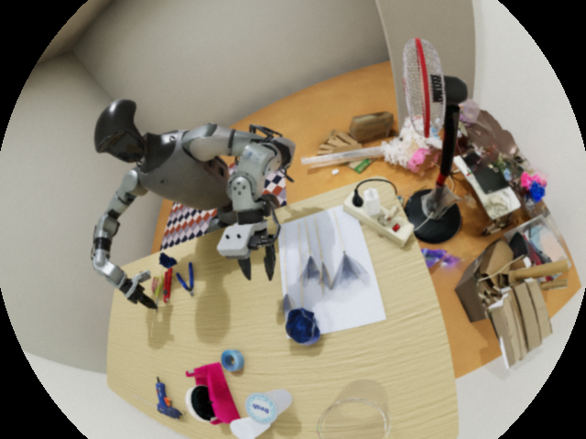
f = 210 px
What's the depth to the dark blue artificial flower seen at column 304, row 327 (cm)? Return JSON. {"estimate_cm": 35.4}
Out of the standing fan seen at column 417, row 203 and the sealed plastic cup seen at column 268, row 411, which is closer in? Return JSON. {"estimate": "sealed plastic cup"}
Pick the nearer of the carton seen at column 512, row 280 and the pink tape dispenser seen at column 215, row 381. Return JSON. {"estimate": "pink tape dispenser"}
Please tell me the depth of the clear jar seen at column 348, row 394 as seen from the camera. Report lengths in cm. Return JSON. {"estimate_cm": 22.5}
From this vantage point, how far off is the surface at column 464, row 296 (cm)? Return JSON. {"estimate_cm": 74.9}
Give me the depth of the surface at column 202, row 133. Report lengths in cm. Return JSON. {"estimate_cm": 41.6}
